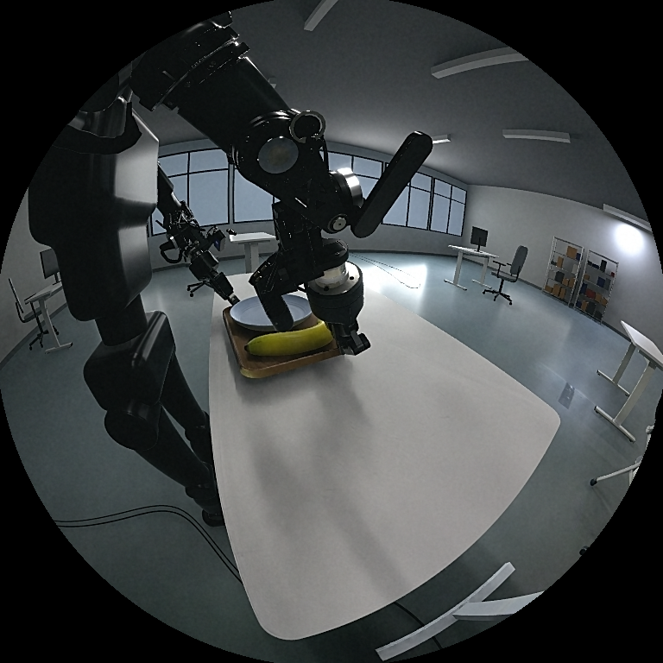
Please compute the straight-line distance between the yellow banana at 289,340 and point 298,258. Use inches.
Around 7.5 inches, point to point.
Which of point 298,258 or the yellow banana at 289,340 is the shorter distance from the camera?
Pretty sure it's point 298,258.
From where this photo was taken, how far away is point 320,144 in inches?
4.5 inches.
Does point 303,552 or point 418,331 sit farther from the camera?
The more distant is point 418,331.
